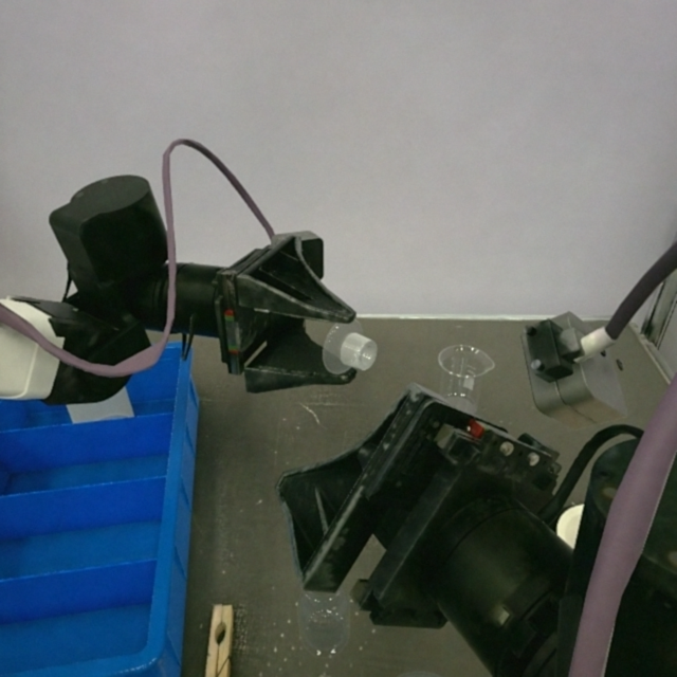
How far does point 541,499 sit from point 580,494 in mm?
341

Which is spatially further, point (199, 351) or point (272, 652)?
point (199, 351)

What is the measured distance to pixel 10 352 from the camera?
0.35 meters

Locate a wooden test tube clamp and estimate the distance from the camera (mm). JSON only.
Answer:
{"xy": [217, 656], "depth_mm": 425}

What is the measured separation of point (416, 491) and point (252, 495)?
1.141ft

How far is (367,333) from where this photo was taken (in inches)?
30.93

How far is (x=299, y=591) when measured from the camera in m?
0.48

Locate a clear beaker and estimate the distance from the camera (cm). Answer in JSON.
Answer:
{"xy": [456, 383], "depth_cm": 61.6}

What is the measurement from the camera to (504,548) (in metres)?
0.21

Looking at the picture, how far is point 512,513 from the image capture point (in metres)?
0.23

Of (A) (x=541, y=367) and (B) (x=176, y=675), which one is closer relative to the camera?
(A) (x=541, y=367)

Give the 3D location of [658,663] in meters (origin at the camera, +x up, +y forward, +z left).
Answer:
(-0.079, 0.137, -0.078)

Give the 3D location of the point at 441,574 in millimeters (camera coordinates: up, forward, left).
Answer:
(-95, 226, -41)

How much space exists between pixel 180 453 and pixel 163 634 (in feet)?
0.52

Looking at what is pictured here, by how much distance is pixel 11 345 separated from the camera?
0.35 metres

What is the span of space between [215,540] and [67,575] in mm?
131

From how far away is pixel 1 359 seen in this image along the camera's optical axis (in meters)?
0.35

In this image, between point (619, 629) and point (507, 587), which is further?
point (507, 587)

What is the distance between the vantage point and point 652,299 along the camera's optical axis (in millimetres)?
821
